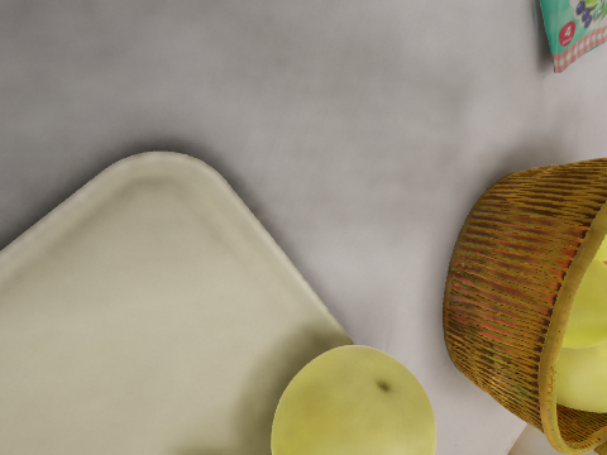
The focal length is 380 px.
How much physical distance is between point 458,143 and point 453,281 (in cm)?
9.4

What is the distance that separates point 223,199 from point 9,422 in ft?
0.358

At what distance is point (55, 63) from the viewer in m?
0.125

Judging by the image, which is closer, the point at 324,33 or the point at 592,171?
the point at 324,33

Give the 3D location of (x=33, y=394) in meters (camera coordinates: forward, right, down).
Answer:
(0.137, -0.097, 0.060)

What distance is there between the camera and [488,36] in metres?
0.249

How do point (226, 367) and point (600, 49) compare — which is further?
point (600, 49)

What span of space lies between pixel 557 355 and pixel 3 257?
248 mm

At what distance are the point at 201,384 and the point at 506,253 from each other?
189 mm

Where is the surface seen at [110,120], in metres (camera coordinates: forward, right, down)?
(0.137, -0.070, -0.039)

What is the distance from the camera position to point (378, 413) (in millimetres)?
153

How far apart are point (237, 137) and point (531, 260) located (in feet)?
0.584

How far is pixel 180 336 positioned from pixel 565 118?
1.168ft

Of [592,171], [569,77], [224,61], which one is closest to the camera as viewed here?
[224,61]

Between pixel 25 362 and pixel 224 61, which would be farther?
pixel 224 61

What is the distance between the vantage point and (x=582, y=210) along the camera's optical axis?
0.684 feet

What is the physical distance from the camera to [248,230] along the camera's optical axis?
0.541ft

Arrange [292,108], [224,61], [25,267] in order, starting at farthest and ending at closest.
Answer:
[292,108] → [224,61] → [25,267]

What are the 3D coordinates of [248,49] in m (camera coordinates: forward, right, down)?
(0.161, -0.023, -0.075)

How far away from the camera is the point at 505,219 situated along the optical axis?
0.802 ft

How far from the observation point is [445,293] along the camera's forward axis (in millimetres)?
273

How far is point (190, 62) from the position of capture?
0.488 ft

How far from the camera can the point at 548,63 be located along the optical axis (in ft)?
0.975
